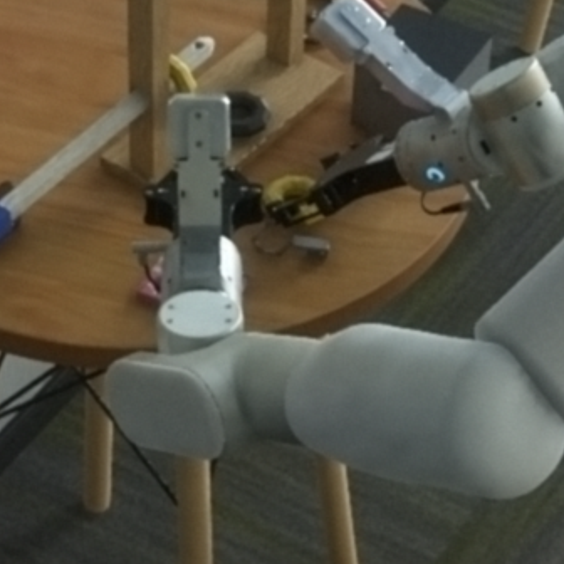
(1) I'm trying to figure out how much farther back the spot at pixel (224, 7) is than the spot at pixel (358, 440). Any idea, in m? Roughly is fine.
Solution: 0.8 m
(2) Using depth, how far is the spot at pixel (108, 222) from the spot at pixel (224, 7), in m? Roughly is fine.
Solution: 0.3 m
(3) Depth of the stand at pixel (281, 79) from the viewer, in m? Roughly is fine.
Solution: 2.2 m
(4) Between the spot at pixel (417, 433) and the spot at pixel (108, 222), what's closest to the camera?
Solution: the spot at pixel (417, 433)
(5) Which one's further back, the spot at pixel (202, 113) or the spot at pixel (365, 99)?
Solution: the spot at pixel (365, 99)
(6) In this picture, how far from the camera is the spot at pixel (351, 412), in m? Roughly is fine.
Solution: 1.4 m
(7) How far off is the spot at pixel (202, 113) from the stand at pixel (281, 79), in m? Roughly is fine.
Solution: 0.5 m
